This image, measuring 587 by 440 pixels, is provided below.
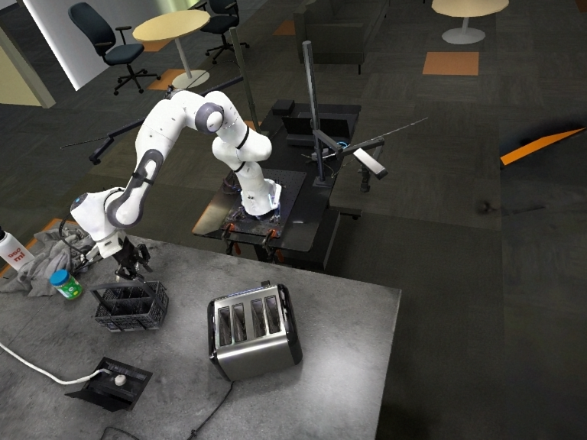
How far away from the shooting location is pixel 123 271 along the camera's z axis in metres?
1.250

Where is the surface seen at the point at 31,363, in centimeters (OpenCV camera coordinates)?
(-100.6, 55.1, 144.4)

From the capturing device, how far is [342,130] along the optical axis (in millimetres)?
1992

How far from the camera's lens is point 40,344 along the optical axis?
1.496 meters

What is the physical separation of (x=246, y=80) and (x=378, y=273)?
60.80 inches

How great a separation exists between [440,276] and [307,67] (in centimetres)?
174.6

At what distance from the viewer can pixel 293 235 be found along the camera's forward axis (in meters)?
1.702

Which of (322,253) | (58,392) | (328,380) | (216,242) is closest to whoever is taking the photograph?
(328,380)

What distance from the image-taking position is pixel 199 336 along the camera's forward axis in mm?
1423

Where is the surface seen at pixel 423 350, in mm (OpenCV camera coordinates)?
(773, 773, 2230)

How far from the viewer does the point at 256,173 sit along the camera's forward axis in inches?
64.00

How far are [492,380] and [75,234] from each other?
7.588ft

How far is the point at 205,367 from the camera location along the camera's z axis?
1.337m

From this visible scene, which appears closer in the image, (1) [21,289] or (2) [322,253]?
(1) [21,289]

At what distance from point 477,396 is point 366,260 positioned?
1067 millimetres

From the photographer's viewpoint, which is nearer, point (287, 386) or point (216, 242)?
point (287, 386)

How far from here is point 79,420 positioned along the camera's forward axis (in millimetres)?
1269
